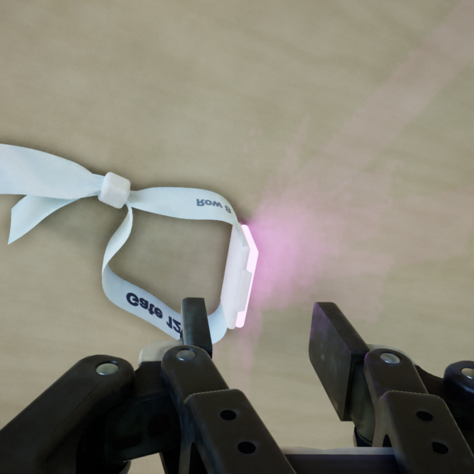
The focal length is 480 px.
**fingertips to point x=2, y=404, full move in tool frame pls
Round it.**
left: 12 cm, down: 8 cm, forward: 7 cm

**I need the approach-axis distance from the fingertips to point x=143, y=285. Round it.**
approx. 6 cm

**Where's point x=355, y=58 relative to you, gripper frame, all three ways? Round it.**
right: 4 cm, up: 9 cm, forward: 4 cm

**Estimate the left/right move needed to align the gripper with point x=143, y=285. Round it.**
left: 4 cm

